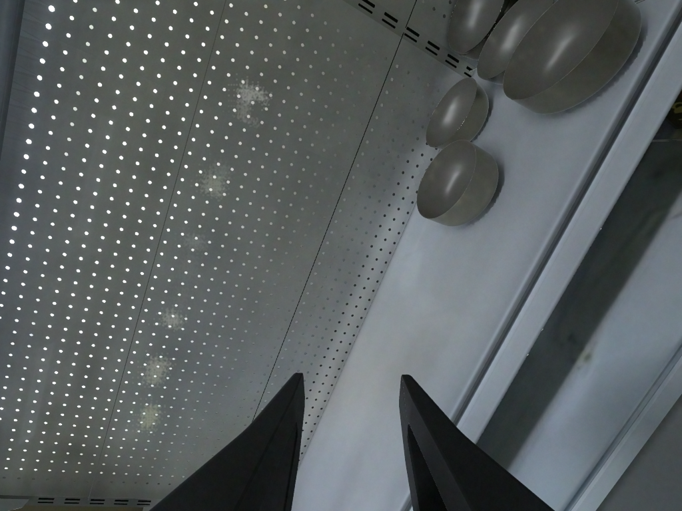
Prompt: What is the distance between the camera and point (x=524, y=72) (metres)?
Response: 0.413

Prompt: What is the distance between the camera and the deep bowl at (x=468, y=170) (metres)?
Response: 0.497

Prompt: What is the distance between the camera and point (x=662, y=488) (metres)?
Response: 0.701

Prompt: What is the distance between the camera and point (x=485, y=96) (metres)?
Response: 0.495

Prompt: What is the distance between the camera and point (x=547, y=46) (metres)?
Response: 0.398

